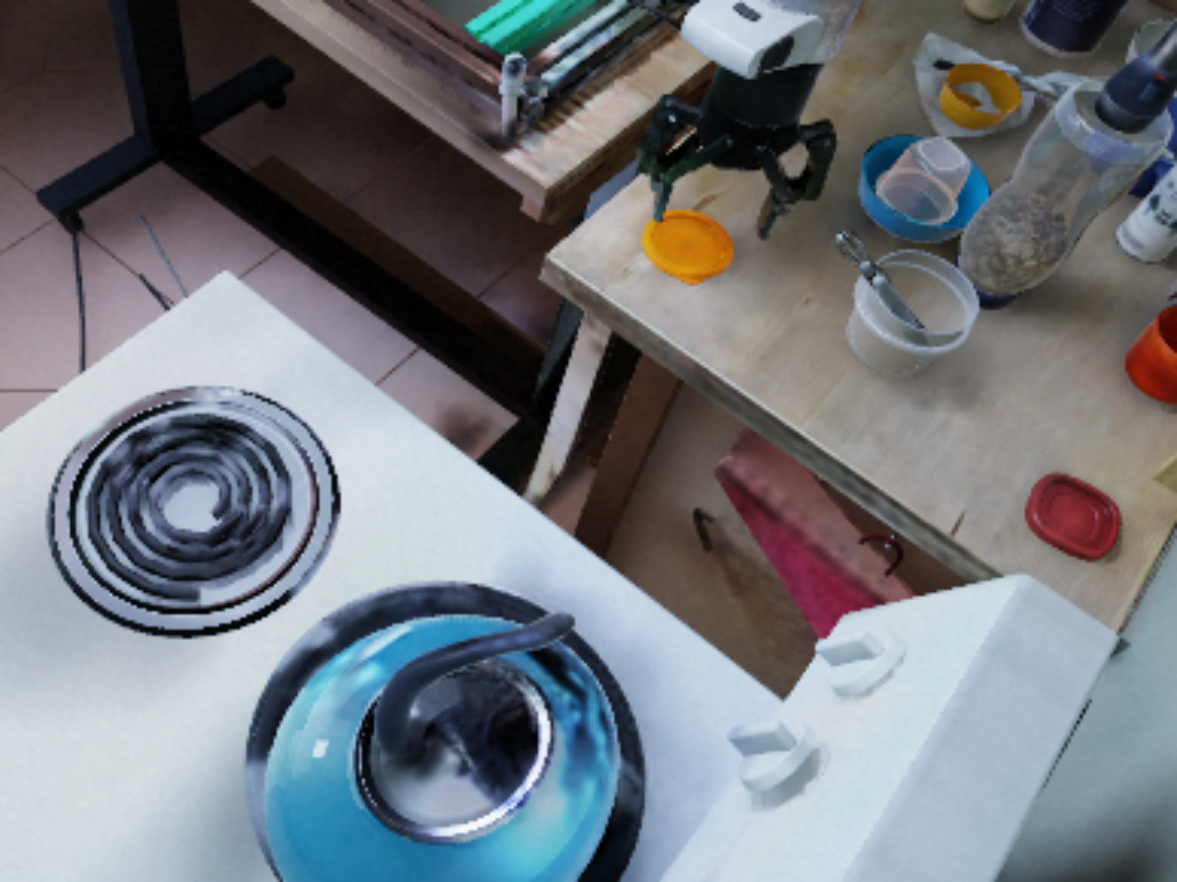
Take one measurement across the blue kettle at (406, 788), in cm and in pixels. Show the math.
Actual size ≈ 19.5 cm
Edges: (265, 793), (616, 782)
Apparent size = sqrt((616 - 265)^2 + (793 - 782)^2) = 351 px
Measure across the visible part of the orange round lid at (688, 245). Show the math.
Actual size ≈ 8.1 cm
Edges: (646, 225), (729, 266)
Apparent size = sqrt((729 - 646)^2 + (266 - 225)^2) = 93 px
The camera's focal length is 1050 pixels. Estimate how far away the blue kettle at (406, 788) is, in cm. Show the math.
Distance from the camera = focal length * actual size / apparent size = 1050 * 19.5 / 351 = 58.3 cm
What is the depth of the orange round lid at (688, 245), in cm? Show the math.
Distance from the camera = focal length * actual size / apparent size = 1050 * 8.1 / 93 = 91.5 cm
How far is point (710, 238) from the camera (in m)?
0.934
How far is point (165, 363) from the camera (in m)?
0.812
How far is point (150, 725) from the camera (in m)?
0.680
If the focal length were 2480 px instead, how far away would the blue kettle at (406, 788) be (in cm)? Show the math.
Distance from the camera = focal length * actual size / apparent size = 2480 * 19.5 / 351 = 137.8 cm
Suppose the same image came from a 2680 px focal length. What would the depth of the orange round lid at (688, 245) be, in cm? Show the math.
Distance from the camera = focal length * actual size / apparent size = 2680 * 8.1 / 93 = 233.4 cm
